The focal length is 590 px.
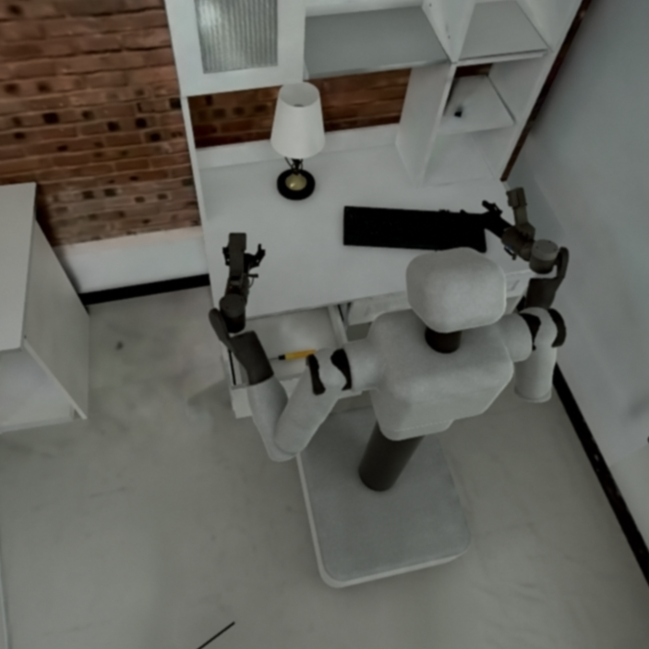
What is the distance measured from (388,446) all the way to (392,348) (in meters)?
0.508

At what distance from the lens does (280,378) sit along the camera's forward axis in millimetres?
1613

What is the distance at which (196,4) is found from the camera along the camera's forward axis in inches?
46.27

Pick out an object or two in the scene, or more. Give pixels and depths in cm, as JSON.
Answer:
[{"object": "table lamp", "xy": [295, 144], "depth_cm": 165.7}]

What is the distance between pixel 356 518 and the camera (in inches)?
75.70

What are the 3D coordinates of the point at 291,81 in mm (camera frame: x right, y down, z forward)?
(-82, -601, 1405)

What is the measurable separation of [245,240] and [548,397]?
839 millimetres

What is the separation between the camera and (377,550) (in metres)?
1.883

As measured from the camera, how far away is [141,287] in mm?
2484

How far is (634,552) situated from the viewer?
217.8 centimetres

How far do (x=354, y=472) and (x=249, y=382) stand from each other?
75.7 cm

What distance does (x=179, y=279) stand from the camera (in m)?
2.497

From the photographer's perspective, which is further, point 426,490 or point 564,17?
point 426,490

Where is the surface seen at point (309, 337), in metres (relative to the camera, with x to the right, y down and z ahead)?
(-0.048, 0.040, 1.894)

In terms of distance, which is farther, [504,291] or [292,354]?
[292,354]

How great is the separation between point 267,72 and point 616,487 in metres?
1.876

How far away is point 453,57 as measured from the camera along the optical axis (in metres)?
1.479

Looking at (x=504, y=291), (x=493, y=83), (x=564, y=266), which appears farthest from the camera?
(x=493, y=83)
